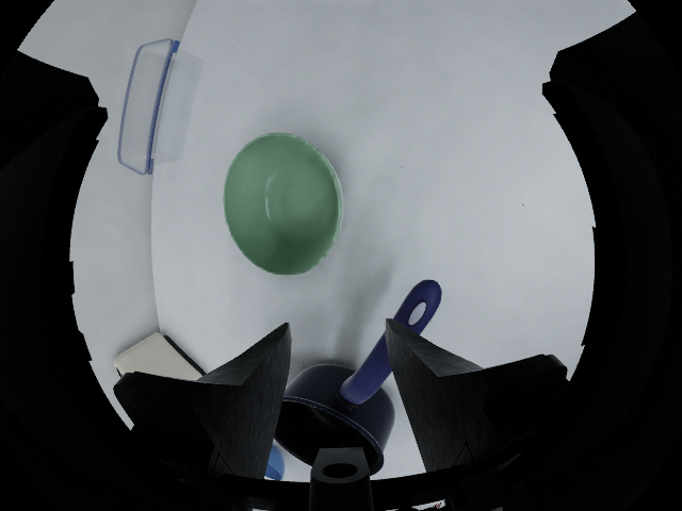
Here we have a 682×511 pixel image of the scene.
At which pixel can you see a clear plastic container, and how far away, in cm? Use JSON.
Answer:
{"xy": [176, 71], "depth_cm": 23.6}

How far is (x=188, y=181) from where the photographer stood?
339 millimetres

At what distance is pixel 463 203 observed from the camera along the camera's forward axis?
21.1 centimetres

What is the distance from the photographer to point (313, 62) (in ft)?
0.723

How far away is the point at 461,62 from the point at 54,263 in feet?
0.866

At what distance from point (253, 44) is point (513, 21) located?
0.285 m

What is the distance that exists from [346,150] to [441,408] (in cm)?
22.7

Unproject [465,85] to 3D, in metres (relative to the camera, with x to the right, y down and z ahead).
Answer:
(0.107, -0.146, 0.177)

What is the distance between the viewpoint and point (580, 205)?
164 millimetres

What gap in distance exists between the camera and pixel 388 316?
272 mm

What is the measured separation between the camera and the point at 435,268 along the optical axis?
0.237 meters

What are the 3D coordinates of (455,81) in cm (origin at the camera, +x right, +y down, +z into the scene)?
(9.9, -15.1, 17.9)

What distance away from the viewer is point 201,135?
30.5cm

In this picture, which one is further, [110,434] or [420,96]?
[420,96]

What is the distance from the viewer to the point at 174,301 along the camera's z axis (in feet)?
1.485

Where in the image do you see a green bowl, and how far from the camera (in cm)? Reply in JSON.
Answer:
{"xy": [272, 179], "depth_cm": 26.2}

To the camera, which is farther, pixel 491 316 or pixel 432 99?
pixel 491 316

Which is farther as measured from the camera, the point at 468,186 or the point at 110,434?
the point at 468,186

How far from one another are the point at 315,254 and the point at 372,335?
11.7cm
